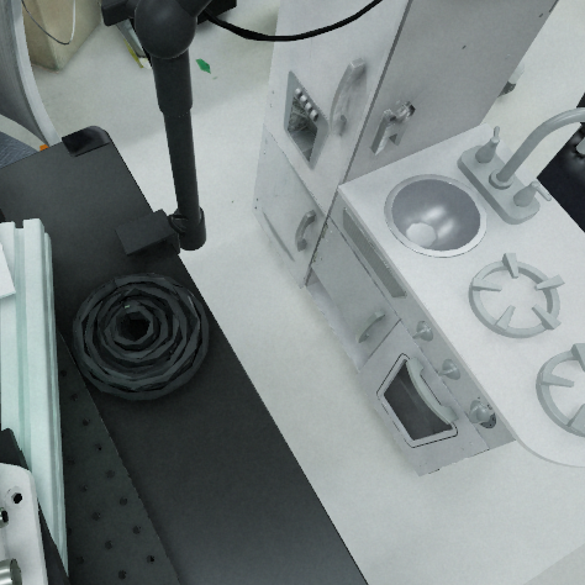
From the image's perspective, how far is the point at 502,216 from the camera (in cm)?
99.3

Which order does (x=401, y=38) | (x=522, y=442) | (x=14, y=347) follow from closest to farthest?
(x=14, y=347)
(x=401, y=38)
(x=522, y=442)

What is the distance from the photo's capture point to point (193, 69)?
5.668 ft

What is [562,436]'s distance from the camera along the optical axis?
830 mm

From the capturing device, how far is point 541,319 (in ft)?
2.927

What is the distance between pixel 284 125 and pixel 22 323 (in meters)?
0.762

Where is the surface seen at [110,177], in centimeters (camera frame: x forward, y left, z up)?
(55.3, 19.7, 12.1)

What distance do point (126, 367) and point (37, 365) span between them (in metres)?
0.077

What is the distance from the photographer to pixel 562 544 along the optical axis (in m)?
1.217

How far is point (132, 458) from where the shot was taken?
42.6cm

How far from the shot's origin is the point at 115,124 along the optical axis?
1.594 m

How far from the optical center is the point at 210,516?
41.6 cm

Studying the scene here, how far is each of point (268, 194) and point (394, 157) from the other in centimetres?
34.6

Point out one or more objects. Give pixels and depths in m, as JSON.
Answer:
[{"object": "toy kitchen", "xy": [399, 362], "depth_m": 1.038}]

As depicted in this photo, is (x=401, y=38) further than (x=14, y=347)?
Yes

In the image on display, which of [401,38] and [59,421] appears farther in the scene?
[401,38]

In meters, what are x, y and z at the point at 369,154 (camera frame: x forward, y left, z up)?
(0.959, -0.111, 0.217)

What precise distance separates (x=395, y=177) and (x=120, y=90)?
1048mm
